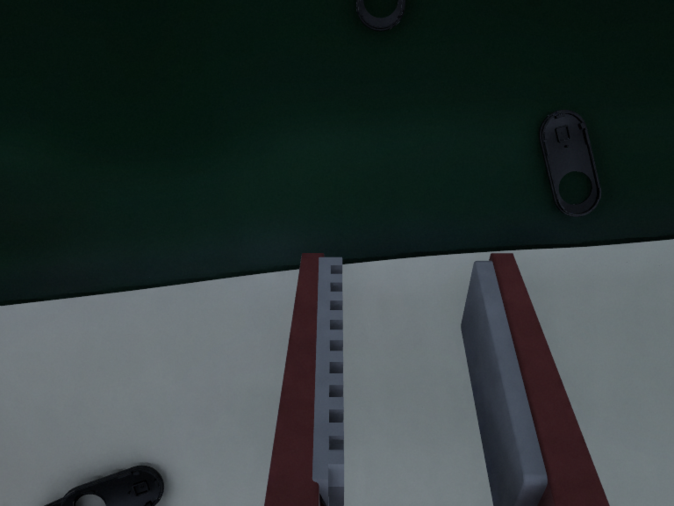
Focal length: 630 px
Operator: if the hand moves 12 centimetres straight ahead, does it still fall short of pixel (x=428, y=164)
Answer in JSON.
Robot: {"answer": false}
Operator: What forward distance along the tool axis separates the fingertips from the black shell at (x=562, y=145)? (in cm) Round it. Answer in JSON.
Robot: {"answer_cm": 8}
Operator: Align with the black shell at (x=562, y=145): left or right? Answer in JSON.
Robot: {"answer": "right"}
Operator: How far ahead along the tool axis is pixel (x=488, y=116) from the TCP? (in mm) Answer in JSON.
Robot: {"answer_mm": 89}
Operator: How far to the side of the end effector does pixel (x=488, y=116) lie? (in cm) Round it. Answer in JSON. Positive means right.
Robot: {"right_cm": 3}
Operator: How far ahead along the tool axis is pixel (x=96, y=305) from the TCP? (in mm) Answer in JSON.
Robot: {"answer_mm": 52}
